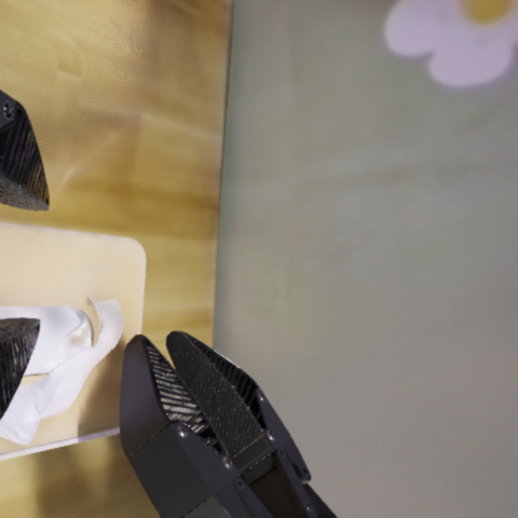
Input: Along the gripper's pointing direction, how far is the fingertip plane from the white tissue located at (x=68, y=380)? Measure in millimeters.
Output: 26 millimeters
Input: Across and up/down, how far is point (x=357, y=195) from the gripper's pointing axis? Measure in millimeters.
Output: Right 178 millimeters, up 63 millimeters
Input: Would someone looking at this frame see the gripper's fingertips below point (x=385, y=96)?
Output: Yes
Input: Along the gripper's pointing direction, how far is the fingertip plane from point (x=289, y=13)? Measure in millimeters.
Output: 247 millimeters
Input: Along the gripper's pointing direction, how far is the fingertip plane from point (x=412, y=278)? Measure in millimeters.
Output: 179 millimeters
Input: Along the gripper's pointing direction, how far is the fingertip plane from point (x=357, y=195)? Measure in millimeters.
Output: 213 millimeters
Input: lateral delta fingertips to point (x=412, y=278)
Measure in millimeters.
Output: Right 210 millimeters
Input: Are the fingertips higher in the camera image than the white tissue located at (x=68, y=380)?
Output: Yes
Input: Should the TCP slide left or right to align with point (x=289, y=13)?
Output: Right
